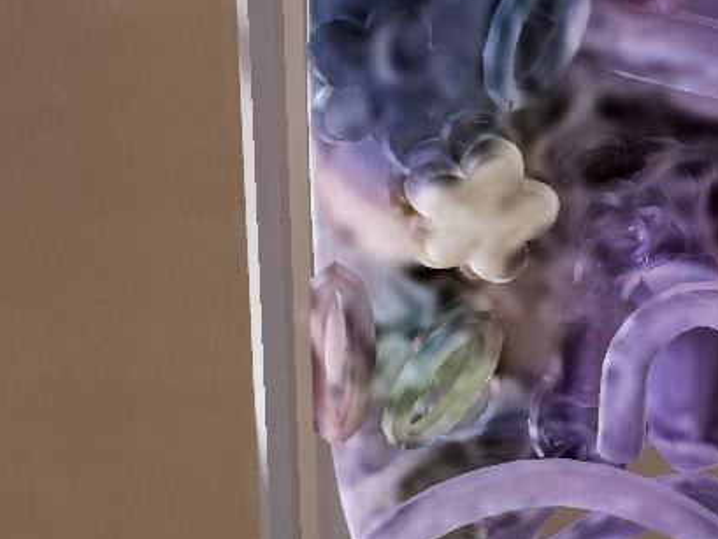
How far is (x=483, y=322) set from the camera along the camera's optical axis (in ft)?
0.491

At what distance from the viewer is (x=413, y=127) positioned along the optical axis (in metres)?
0.152

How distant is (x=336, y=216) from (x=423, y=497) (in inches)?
1.51

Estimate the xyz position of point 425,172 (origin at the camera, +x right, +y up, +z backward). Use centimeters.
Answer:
(0.8, 1.2, -14.6)

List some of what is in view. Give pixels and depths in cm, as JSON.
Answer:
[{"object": "lilac hair clip", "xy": [710, 46], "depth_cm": 15.4}, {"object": "blue flower hair clip", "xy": [394, 93], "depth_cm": 15.0}, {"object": "blue-grey oval hair clip", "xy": [574, 2], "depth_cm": 14.7}, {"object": "cream flower hair clip", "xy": [464, 215], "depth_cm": 14.6}]

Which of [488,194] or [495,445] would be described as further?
[495,445]

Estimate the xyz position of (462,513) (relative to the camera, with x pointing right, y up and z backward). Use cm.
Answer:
(1.2, -2.9, -14.6)

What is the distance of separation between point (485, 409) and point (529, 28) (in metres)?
0.050

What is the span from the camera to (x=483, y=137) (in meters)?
0.154

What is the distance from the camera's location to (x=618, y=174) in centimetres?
15.6

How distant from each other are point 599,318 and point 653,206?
16 mm

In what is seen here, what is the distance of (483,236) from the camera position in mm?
147

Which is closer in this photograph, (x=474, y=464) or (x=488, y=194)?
(x=488, y=194)

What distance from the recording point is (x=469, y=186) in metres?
0.146

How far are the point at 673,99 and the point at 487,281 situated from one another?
1.32 inches

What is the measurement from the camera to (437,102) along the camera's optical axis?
0.499ft

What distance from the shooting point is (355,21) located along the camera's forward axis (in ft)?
0.494
